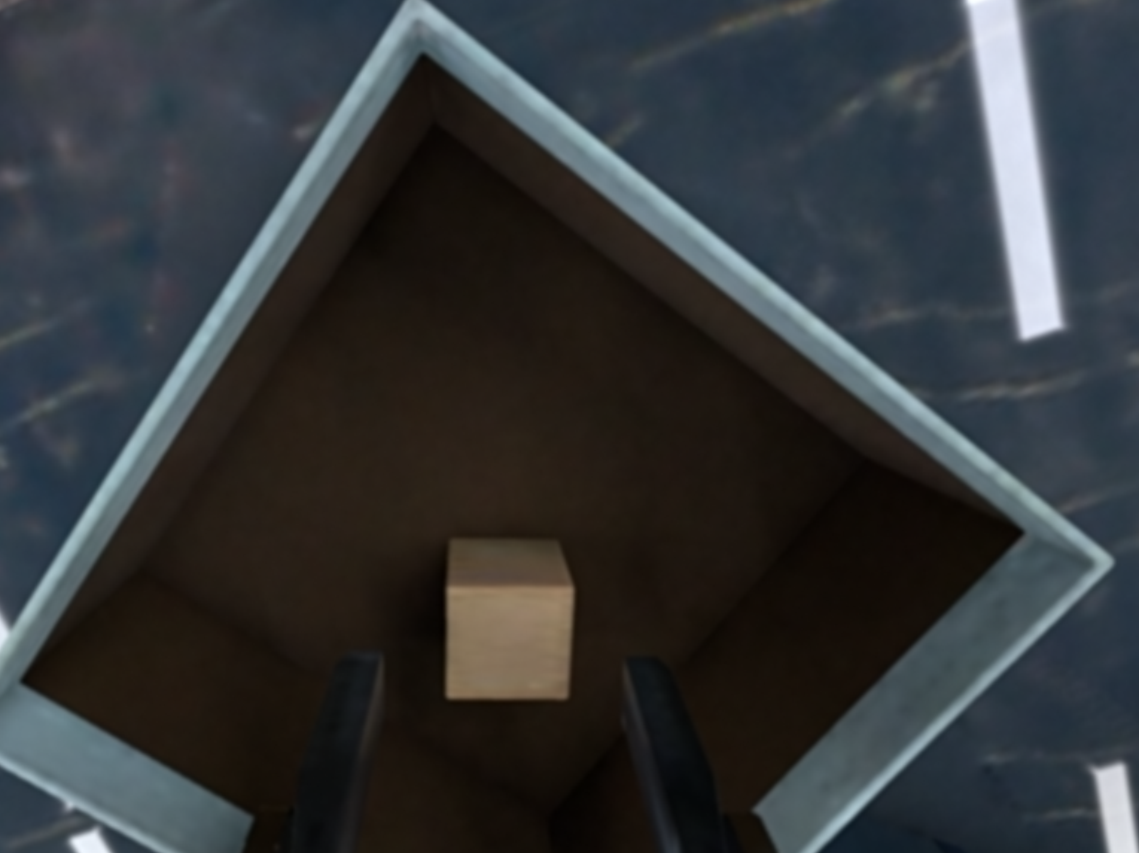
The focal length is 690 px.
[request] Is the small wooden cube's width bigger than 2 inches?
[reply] Nope
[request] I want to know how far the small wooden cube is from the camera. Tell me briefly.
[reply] The depth at the small wooden cube is 6.3 inches.
